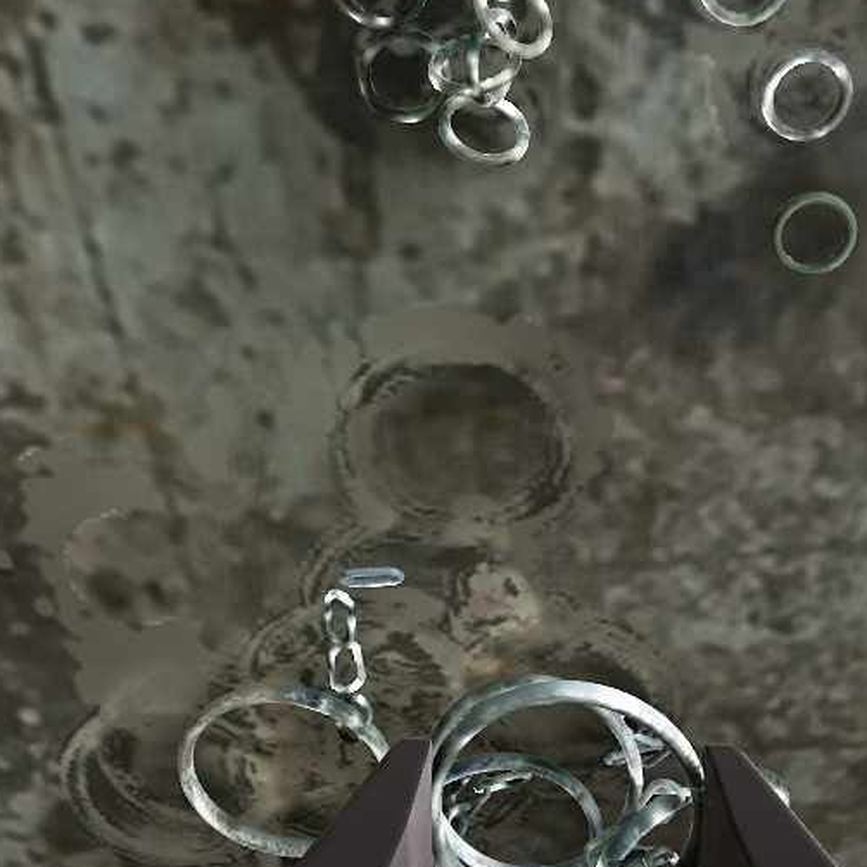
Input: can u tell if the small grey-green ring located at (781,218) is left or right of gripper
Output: right
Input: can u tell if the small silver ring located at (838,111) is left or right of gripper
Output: right
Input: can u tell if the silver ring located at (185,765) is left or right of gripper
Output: left
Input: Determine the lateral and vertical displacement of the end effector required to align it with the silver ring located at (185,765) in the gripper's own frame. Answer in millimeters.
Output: left: 46 millimeters, then down: 23 millimeters
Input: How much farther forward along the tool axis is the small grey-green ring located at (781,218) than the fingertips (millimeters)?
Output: about 28 millimeters
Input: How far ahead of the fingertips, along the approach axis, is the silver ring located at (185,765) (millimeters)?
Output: about 27 millimeters
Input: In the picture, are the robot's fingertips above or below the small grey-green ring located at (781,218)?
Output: below
